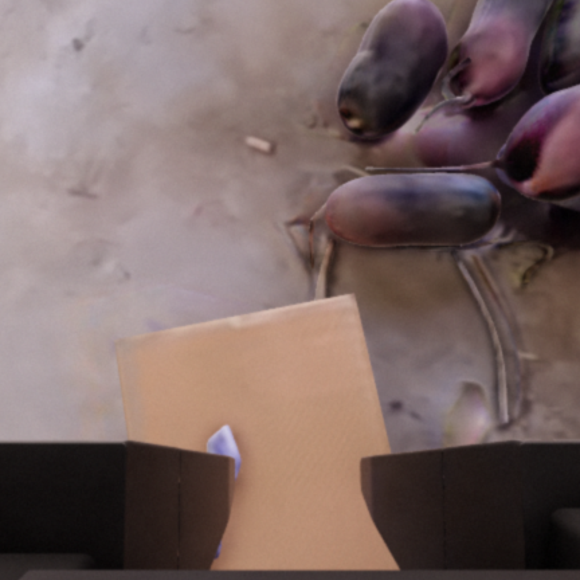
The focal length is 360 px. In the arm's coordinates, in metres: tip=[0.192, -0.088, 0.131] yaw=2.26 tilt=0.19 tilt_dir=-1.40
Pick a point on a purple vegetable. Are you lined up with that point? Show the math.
Purple vegetable: at (465, 198)
Spot straight below the gripper: (311, 437)
Offset right in the image: about 0.118 m
Offset up in the image: about 0.172 m
Image right, in the arm's axes = (cos(yaw), sin(yaw)) = (cos(2.26), sin(2.26)) = (-0.636, 0.772)
Image up, in the arm's axes = (-sin(yaw), cos(yaw)) = (-0.772, -0.636)
Move = offset right * image right + offset up * image up = 0.118 * (-0.636, 0.772) + 0.172 * (-0.772, -0.636) = (-0.208, -0.018) m
Target = tip + move = (0.192, -0.088) + (-0.208, -0.018) = (-0.016, -0.106) m
Length of the move = sqrt((-0.208)^2 + (-0.018)^2) = 0.209 m
Lined up (within 0.02 m)? 0.209 >= 0.02, so no
